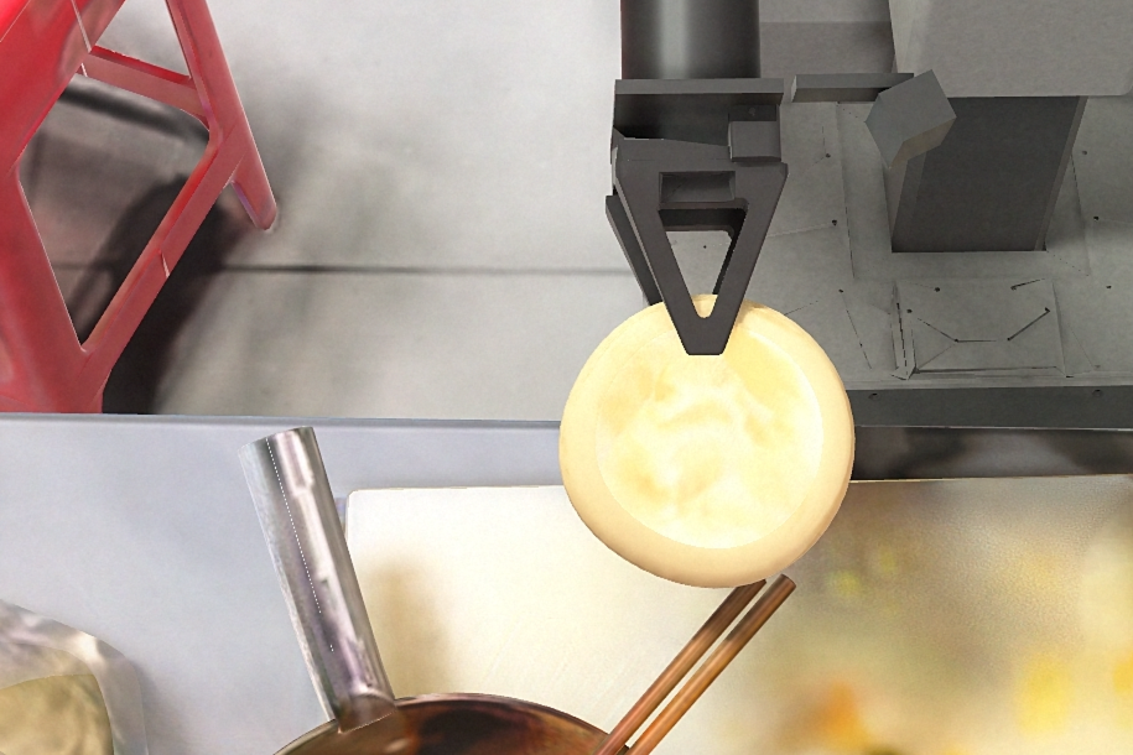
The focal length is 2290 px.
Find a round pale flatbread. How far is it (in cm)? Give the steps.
Location: (658, 437)
Edges: (579, 375), (840, 505)
Apparent size = sqrt((840 - 579)**2 + (505 - 375)**2) = 292 px
Actual size ~ 11.4 cm
Distance = focal length * actual size / apparent size = 2290 * 11.4 / 292 = 89.4 cm
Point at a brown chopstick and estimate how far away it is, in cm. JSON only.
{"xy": [702, 645], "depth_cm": 92.3}
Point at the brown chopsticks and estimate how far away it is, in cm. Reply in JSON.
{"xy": [742, 639], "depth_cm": 92.2}
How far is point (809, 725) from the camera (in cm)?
100.1
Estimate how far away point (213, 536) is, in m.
1.058
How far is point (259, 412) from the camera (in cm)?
198.9
